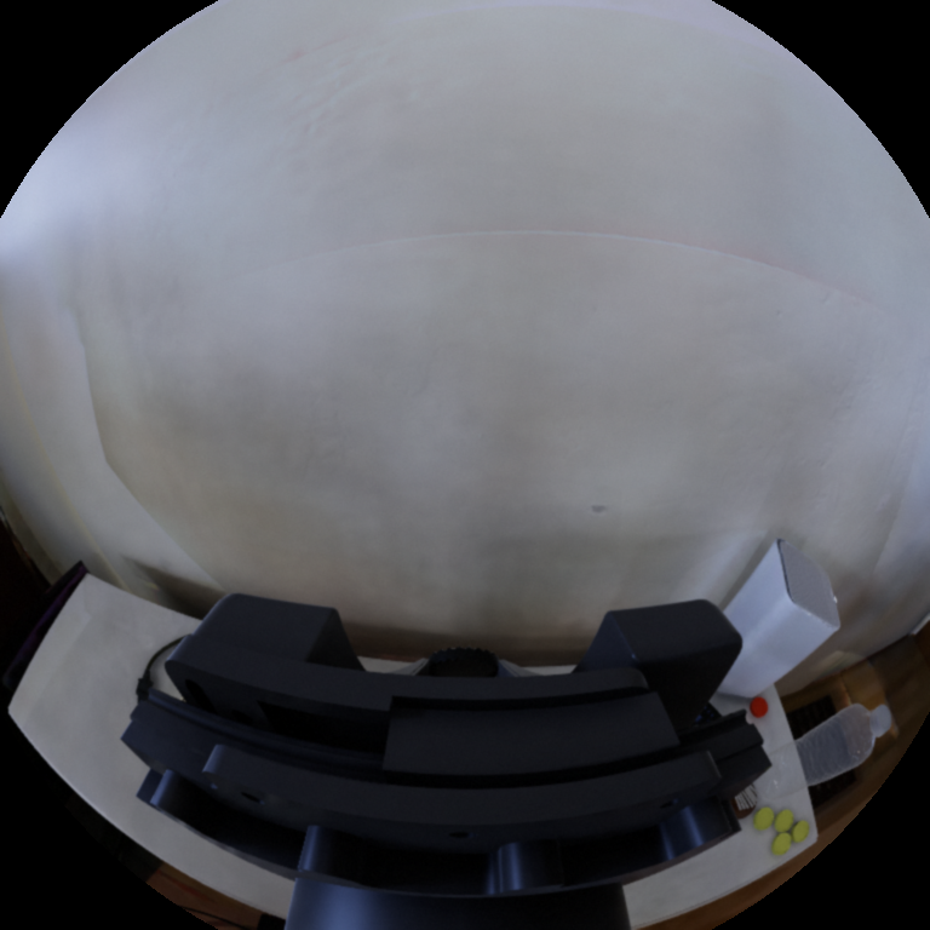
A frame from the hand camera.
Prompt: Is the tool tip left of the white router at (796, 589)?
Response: yes

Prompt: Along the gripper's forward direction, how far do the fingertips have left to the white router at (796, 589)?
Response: roughly 8.1 cm

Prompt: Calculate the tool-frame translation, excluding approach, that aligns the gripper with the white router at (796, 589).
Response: right 32.7 cm / down 6.4 cm

